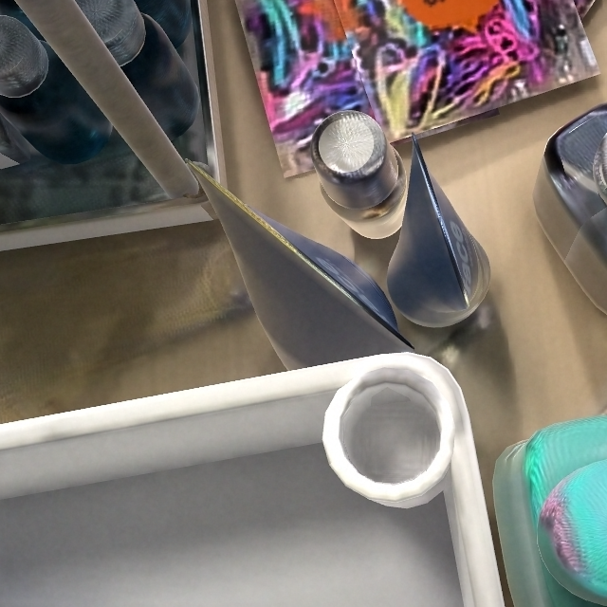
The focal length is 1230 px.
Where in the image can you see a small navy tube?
(423, 266)

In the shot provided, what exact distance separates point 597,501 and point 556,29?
230 mm

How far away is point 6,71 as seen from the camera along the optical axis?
39.4 centimetres

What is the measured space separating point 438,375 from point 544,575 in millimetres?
203

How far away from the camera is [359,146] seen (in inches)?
14.81

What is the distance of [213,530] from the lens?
17.0cm

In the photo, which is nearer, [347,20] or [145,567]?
[145,567]

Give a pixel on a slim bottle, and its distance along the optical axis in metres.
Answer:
[362, 147], 0.376 metres

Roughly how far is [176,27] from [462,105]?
11.1cm

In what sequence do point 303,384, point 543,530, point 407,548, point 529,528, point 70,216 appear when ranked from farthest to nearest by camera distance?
point 70,216 > point 529,528 > point 543,530 > point 407,548 > point 303,384

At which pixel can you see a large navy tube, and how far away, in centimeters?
(320, 307), 34.2 centimeters

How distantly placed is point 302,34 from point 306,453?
32.5 cm

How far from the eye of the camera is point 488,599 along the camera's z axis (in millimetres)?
124

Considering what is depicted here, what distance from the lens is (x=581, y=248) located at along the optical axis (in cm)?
40.9

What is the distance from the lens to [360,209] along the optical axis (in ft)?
1.33

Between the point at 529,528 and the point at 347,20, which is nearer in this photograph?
the point at 529,528

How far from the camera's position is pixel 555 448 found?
1.054 ft

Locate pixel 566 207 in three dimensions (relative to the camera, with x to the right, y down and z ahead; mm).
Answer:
(85, -31, 398)

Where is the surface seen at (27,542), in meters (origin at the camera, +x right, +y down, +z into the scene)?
(-0.039, 0.034, 0.173)

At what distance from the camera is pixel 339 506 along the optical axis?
0.552 ft
